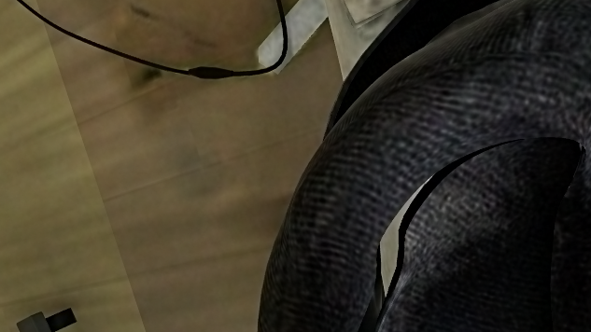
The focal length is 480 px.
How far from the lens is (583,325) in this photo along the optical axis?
98 millimetres

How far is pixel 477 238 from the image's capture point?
0.125 meters

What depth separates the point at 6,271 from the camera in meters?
1.468

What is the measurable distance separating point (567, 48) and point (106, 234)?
125.8 cm

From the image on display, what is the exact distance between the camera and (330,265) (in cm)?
9.8

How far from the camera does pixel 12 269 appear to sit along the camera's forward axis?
4.759 feet

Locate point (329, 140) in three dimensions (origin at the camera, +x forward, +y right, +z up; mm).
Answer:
(106, 8, 6)

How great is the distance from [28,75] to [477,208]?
1368mm

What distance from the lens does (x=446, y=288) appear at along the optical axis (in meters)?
0.132

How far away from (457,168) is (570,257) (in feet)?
0.115

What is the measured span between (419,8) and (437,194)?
9.0cm

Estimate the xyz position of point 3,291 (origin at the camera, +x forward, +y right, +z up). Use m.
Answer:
(1.491, -0.820, -0.363)

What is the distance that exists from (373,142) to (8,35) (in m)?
1.426

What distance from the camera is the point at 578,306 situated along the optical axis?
0.101m

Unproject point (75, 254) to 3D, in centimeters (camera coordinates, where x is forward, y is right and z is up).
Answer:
(130.1, -54.6, -22.7)

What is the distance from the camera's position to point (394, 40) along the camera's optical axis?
0.602ft

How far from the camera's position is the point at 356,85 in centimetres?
19.1

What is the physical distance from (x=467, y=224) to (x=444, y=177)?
1.7 cm
